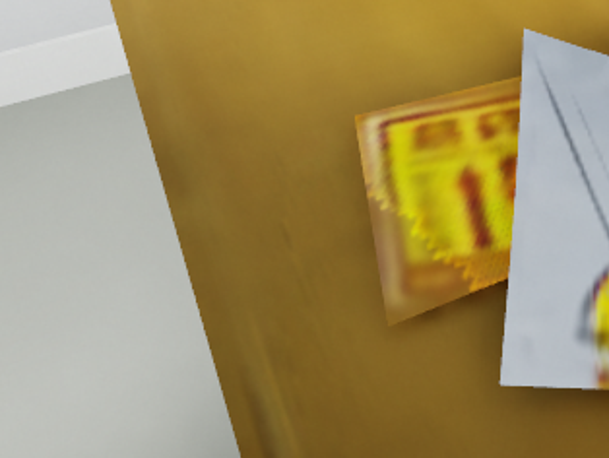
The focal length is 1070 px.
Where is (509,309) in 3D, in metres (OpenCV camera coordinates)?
(0.033, 0.013, 0.173)

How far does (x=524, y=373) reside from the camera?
16.5 centimetres

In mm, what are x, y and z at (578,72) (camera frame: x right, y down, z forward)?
(55, -31, 207)

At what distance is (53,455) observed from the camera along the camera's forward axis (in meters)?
1.123

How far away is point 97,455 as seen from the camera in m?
1.112

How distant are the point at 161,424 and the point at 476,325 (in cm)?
97.9

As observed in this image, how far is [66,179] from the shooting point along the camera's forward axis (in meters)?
1.445

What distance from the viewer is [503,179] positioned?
0.655 feet

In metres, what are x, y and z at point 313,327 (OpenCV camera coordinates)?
(0.002, 0.017, 0.184)

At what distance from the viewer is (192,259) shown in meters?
0.202

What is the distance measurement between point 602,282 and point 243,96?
97 millimetres

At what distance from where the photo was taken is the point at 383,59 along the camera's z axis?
23.8 centimetres

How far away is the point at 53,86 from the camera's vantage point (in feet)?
5.226

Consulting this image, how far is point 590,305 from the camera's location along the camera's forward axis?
0.561ft
